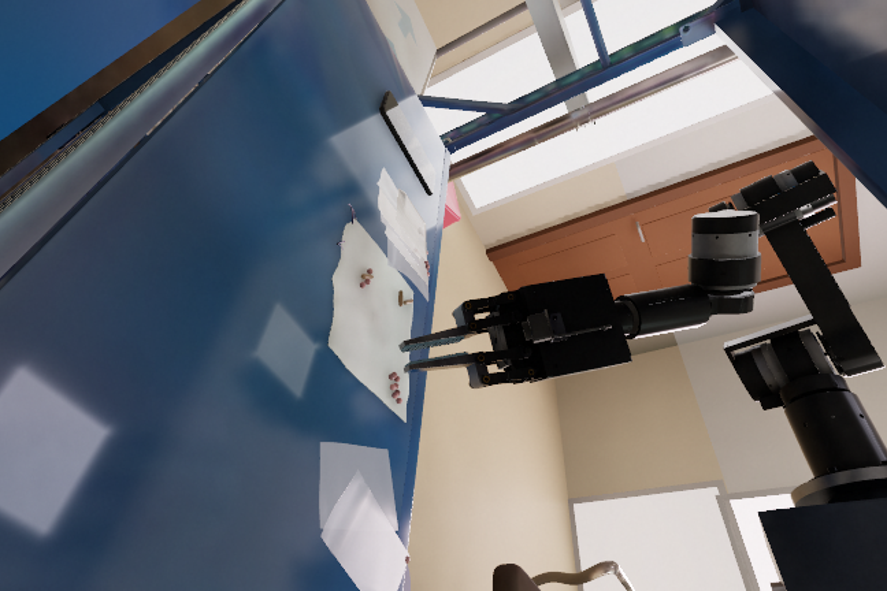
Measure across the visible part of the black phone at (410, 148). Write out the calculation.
True span ≈ 15.3 cm
Opposite edges: (383, 98), (433, 188)
Span in the image = √((433 - 383)² + (188 - 98)²) = 103 px
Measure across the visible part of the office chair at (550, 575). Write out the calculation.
True span ≈ 37.2 cm
Opposite edges: (493, 575), (625, 575)
Span in the image = 625 - 493 = 132 px
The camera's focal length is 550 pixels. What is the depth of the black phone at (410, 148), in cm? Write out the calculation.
Depth = focal length · true span / span in the image = 550 · 15.3 / 103 = 81.7 cm
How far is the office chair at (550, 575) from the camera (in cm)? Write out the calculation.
Depth = focal length · true span / span in the image = 550 · 37.2 / 132 = 155.0 cm
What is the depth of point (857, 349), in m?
0.802
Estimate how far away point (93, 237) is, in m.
0.303
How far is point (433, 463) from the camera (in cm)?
224.3
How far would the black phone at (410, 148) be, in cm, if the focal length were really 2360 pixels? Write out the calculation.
Depth = focal length · true span / span in the image = 2360 · 15.3 / 103 = 350.6 cm
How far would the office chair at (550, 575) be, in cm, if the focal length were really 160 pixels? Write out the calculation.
Depth = focal length · true span / span in the image = 160 · 37.2 / 132 = 45.1 cm
